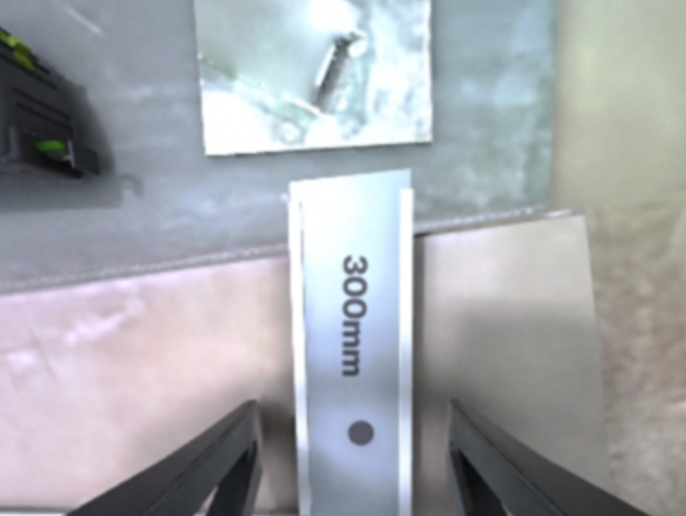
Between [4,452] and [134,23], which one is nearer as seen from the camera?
[4,452]

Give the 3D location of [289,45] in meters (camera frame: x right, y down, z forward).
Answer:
(-0.023, -0.089, 0.145)

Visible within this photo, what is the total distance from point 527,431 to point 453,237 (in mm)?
69

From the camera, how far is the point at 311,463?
3.31 inches

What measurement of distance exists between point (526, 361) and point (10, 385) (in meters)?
0.176

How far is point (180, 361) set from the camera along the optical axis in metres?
0.098

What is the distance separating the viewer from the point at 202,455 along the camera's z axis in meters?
0.059

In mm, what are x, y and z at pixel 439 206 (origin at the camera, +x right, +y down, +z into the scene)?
(45, -21, 143)

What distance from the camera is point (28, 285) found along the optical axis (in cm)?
14.9

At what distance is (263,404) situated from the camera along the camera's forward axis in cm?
9.6

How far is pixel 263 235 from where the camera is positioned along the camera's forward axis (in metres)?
0.146

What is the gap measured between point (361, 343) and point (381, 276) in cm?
2.0

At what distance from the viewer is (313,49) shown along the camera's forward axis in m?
0.145

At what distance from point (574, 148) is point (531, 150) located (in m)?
0.023

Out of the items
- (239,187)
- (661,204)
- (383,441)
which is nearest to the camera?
(383,441)

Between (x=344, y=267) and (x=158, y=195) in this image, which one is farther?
(x=158, y=195)

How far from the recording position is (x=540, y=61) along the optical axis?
144 mm
